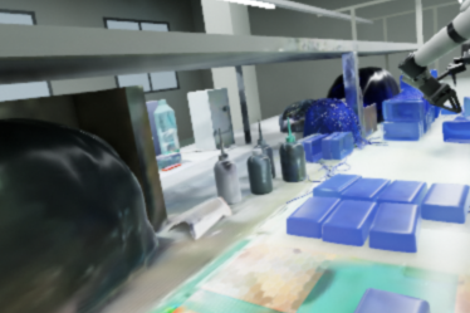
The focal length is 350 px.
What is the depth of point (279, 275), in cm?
57.3
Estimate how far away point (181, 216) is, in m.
0.899
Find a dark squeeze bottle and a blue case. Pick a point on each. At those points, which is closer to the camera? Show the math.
Dark squeeze bottle: at (263, 177), depth ≈ 96.6 cm
Blue case: at (406, 219), depth ≈ 63.4 cm
Depths: 63.4 < 96.6
Closer: blue case
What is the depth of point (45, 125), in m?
0.572
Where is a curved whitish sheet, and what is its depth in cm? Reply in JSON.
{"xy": [220, 208], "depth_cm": 85.8}
